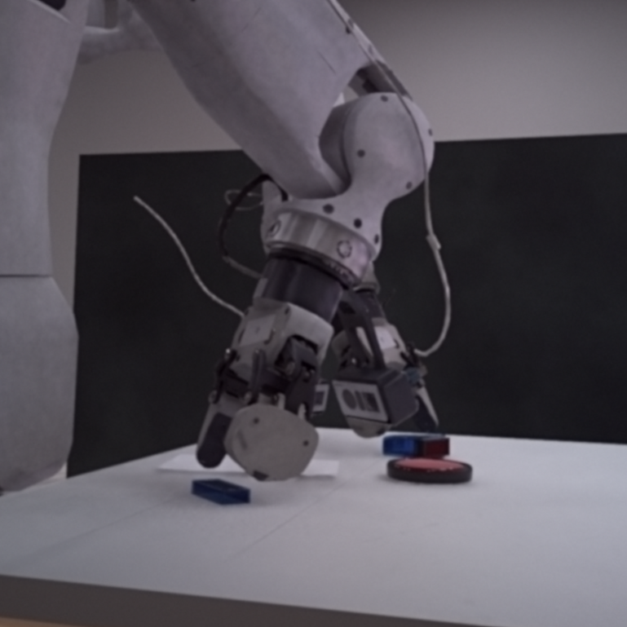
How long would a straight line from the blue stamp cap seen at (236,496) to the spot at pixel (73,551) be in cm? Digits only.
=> 16.2
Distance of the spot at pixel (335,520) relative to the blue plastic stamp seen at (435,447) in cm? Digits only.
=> 34.5
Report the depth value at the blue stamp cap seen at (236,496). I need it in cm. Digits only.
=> 60.5
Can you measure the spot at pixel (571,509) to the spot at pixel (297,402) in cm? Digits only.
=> 20.3
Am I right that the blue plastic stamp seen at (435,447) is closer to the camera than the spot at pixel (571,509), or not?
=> no
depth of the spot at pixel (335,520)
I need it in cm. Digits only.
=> 56.4
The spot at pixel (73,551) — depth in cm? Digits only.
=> 45.8
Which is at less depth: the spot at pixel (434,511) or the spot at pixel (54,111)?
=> spot at pixel (434,511)
